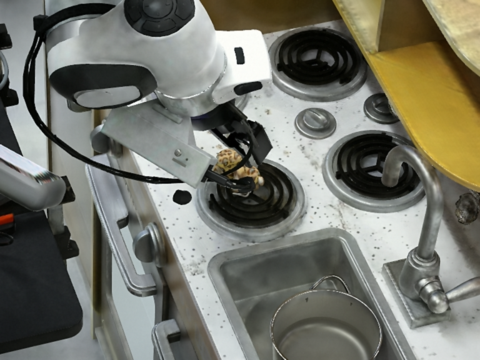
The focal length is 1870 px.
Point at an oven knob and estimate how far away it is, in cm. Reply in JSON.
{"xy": [145, 247], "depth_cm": 228.9}
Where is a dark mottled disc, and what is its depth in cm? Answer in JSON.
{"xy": [466, 205], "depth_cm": 219.8}
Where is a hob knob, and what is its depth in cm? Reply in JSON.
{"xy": [320, 121], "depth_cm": 236.2}
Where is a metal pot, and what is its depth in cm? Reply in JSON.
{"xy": [332, 314], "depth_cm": 222.4}
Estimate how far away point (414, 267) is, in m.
2.14
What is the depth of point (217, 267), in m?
2.21
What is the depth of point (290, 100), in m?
2.41
